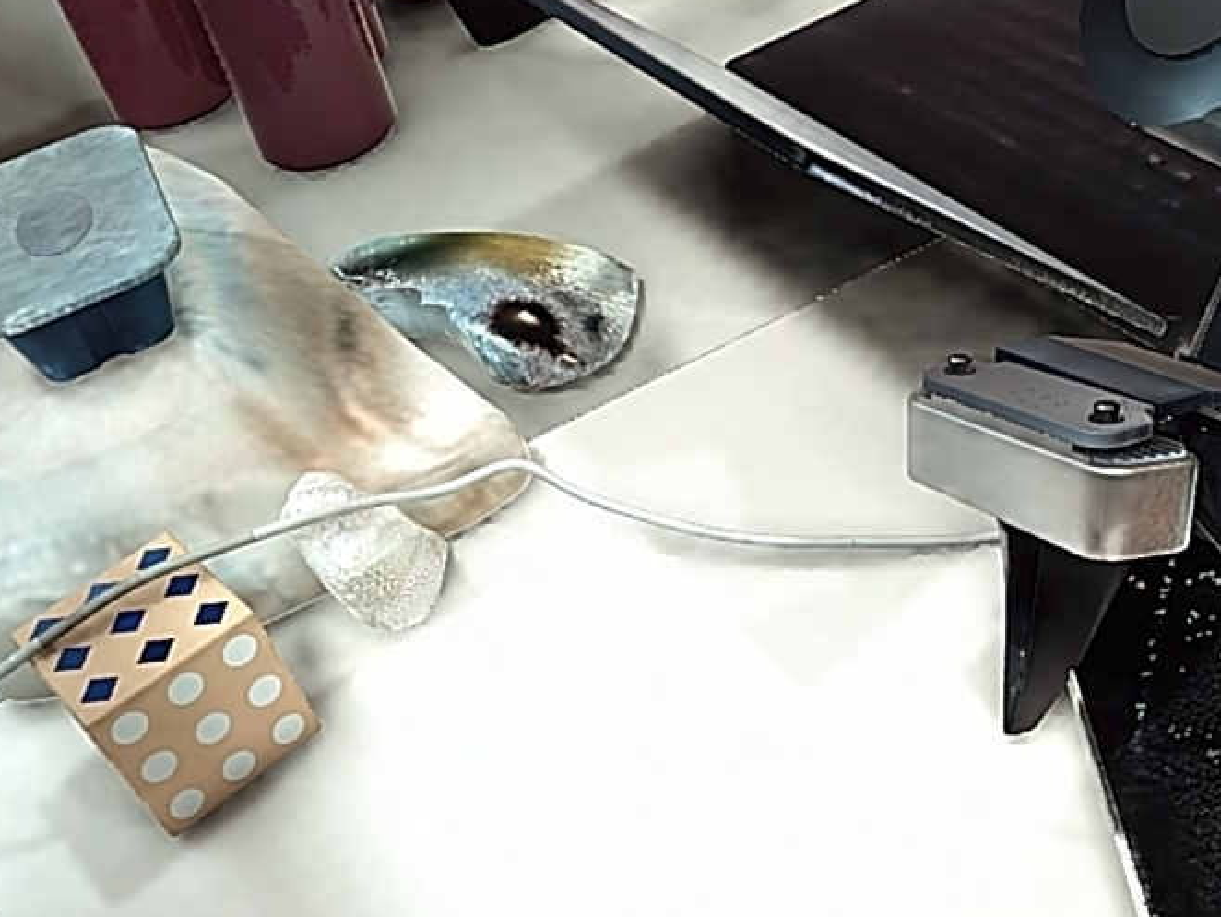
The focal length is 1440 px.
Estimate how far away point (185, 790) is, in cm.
44.8
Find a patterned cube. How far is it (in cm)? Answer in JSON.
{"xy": [207, 685], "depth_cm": 43.5}
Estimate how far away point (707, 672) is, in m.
0.46
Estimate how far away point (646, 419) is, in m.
0.56
